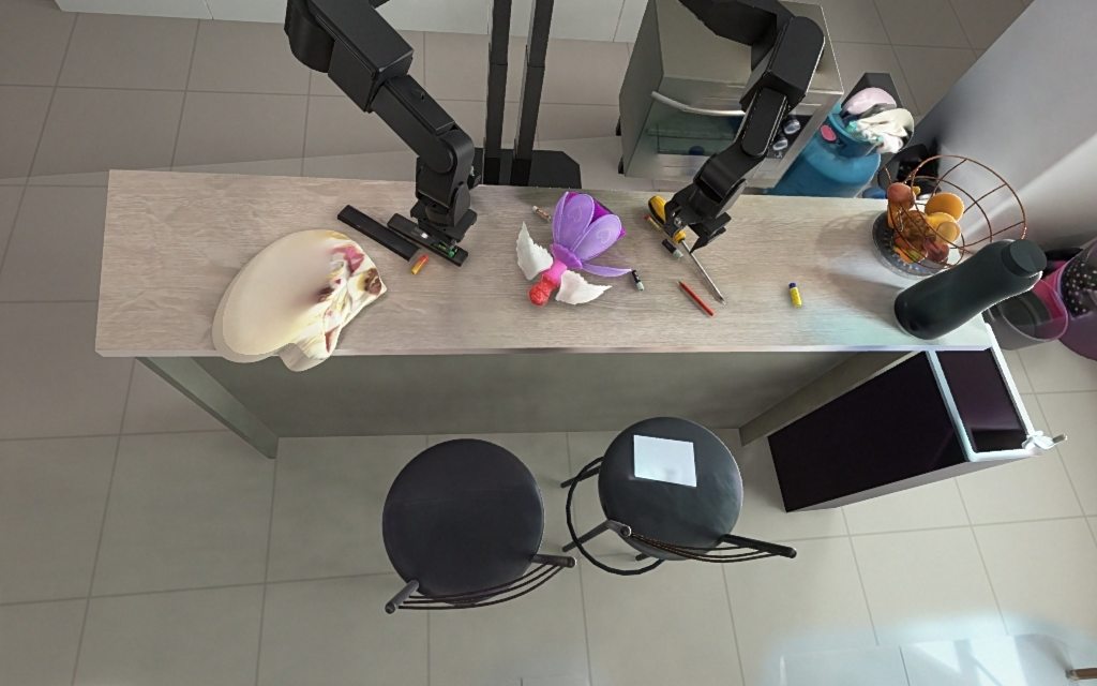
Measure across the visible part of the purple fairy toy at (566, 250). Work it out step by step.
Actual size ≈ 20.5 cm
Edges: (519, 266), (624, 231)
Size in pixels = sqrt((624 - 519)^2 + (266 - 231)^2) = 111 px
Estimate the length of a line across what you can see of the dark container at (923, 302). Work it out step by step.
Actual size ≈ 9.7 cm
Edges: (958, 263), (983, 310)
Size in pixels = sqrt((983 - 958)^2 + (310 - 263)^2) = 53 px
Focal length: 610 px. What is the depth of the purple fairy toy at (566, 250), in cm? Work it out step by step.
Distance from the camera = focal length * actual size / size in pixels = 610 * 20.5 / 111 = 112.7 cm
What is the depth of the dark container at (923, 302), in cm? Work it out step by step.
Distance from the camera = focal length * actual size / size in pixels = 610 * 9.7 / 53 = 111.6 cm
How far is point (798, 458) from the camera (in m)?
2.028
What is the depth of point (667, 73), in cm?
192.9
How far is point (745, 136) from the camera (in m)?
1.040
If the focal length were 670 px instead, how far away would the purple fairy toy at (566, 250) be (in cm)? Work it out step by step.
Distance from the camera = focal length * actual size / size in pixels = 670 * 20.5 / 111 = 123.7 cm
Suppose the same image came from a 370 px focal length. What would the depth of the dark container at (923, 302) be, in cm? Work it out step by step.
Distance from the camera = focal length * actual size / size in pixels = 370 * 9.7 / 53 = 67.7 cm
